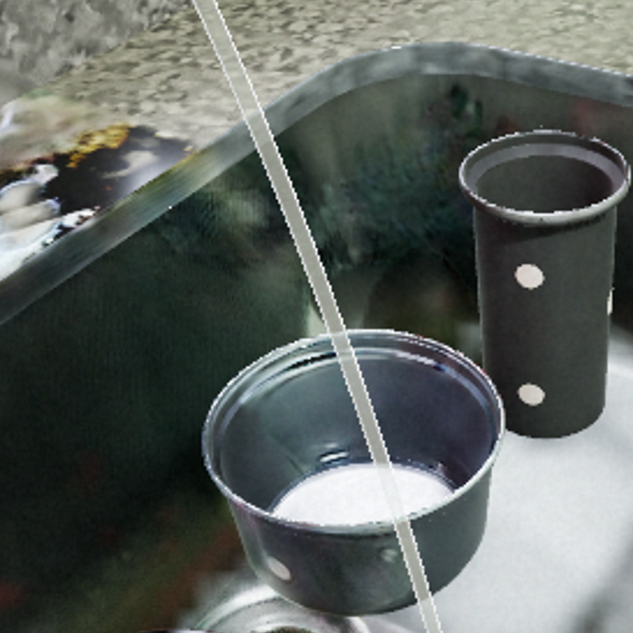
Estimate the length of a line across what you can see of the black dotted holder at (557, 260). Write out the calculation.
Physical size: about 15.7 cm
Edge pixels: (544, 132), (544, 438)
Size in the image = 438 - 132 = 306 px
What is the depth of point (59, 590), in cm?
57.0
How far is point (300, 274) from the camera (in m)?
0.67
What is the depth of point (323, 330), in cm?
70.6
